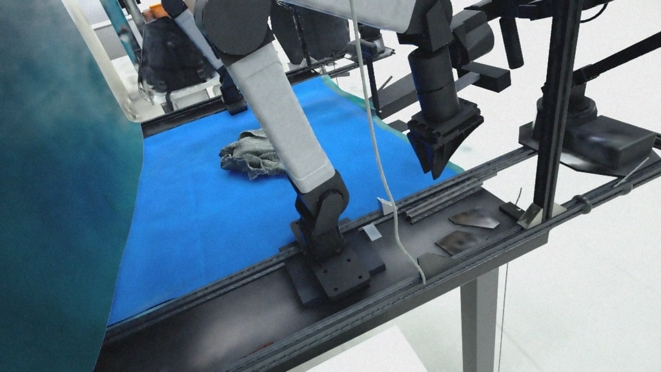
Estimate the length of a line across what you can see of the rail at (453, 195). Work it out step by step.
True size ≈ 16.2 cm
Opposite edges: (406, 220), (482, 181)
Size in the image = √((482 - 406)² + (220 - 181)²) = 85 px
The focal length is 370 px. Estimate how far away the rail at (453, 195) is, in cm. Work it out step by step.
Distance from the camera = focal length × true size / size in the image = 370 × 16.2 / 85 = 70.5 cm
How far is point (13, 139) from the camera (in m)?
0.634
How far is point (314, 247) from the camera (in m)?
0.572
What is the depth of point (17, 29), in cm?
80.2
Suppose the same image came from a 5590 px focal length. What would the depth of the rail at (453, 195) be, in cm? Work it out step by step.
Distance from the camera = focal length × true size / size in the image = 5590 × 16.2 / 85 = 1065.4 cm
